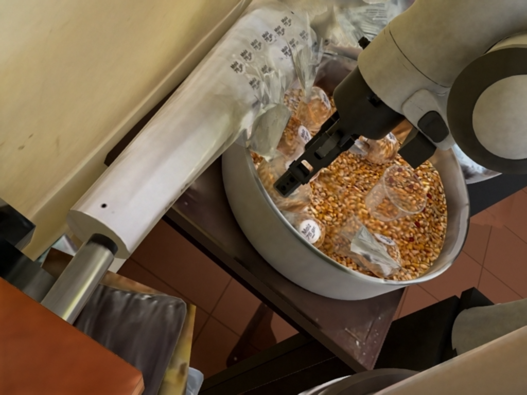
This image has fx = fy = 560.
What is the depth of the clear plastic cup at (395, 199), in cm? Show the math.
True size: about 8.5 cm
Endpoints: (380, 220), (415, 174)
Size in the image = sqrt((415 - 380)^2 + (220 - 174)^2) = 58 px
Distance from the camera = focal length * true size / size in the image = 560 * 8.5 / 58 = 82.1 cm
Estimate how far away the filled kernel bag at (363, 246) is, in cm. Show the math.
True size: about 10.1 cm
Endpoints: (340, 228), (404, 278)
Size in the image = sqrt((404 - 340)^2 + (278 - 228)^2) = 81 px
Distance from the camera = focal length * true size / size in the image = 560 * 10.1 / 81 = 69.8 cm
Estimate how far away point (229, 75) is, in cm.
71.0
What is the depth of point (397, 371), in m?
0.303
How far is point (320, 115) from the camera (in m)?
0.766
